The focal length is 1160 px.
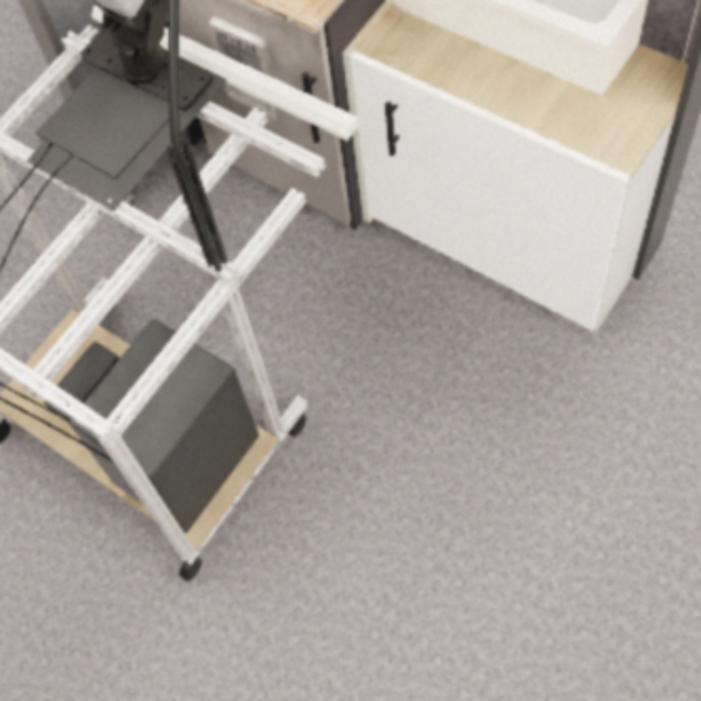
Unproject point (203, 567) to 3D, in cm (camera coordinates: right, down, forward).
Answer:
(-24.6, 35.7, 193.0)

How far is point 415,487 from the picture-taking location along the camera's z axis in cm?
196.5

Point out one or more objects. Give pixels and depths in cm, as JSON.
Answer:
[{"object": "cupboard door", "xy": [556, 194], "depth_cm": 175.3}]

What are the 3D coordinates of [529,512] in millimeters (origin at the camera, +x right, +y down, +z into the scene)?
(286, 260, 1933)

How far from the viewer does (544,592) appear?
1.876m

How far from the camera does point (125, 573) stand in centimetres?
193.4

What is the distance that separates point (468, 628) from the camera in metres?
1.859

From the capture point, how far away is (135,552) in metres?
1.949

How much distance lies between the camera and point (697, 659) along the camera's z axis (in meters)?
1.818

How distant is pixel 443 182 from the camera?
191.5 centimetres

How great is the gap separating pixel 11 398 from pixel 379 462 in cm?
64.7

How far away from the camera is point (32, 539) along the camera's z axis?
6.465 feet
